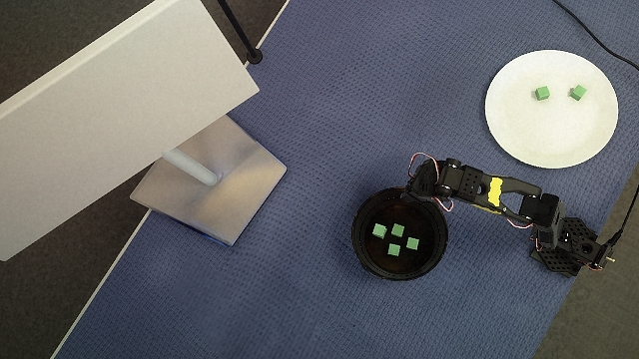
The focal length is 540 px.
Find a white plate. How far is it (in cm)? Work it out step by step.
Pixel: (537, 124)
Opposite edges: (485, 109), (618, 109)
Apparent size = 618 - 485 = 133 px
Actual size ~ 24.8 cm
Distance = focal length * actual size / apparent size = 540 * 24.8 / 133 = 100.7 cm
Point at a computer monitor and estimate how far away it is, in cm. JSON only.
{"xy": [216, 178], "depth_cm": 113.2}
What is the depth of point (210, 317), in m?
1.087
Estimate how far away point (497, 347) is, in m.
0.996
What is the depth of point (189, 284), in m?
1.109
